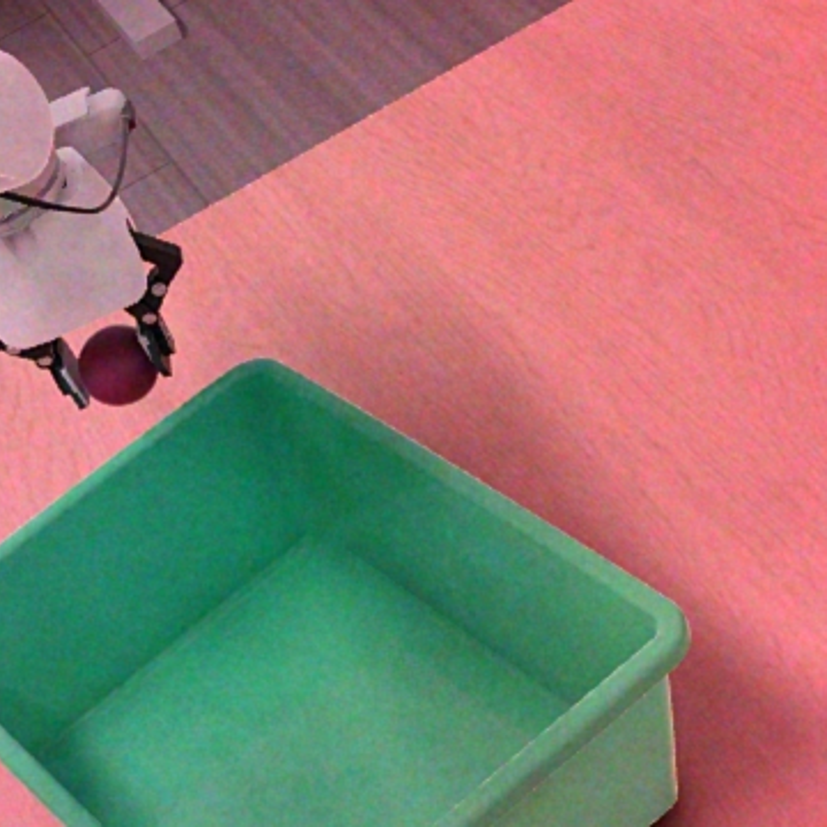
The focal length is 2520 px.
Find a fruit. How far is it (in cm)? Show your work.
Pixel: (118, 361)
Edges: (96, 333), (133, 403)
Apparent size = sqrt((133 - 96)^2 + (403 - 333)^2) = 79 px
True size ≈ 5.2 cm
Depth = focal length * true size / apparent size = 2520 * 5.2 / 79 = 165.9 cm
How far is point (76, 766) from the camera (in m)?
1.545
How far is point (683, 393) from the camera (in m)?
1.583
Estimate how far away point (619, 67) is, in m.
1.884
